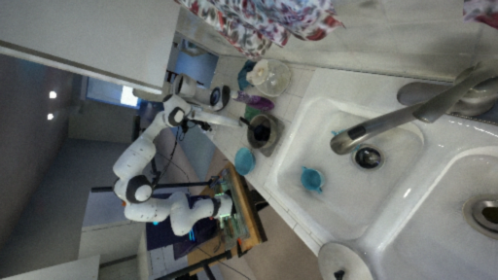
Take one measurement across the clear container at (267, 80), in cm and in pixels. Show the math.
True size ~ 14.7 cm
Opposite edges: (258, 89), (284, 64)
Size in pixels = sqrt((284 - 258)**2 + (89 - 64)**2) = 36 px
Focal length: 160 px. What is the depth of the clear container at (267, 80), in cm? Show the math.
Distance = focal length * true size / size in pixels = 160 * 14.7 / 36 = 65.3 cm
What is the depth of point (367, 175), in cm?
65.4
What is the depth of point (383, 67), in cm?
47.0
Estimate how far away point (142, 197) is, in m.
0.697
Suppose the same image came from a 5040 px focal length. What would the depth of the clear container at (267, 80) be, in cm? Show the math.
Distance = focal length * true size / size in pixels = 5040 * 14.7 / 36 = 2058.0 cm
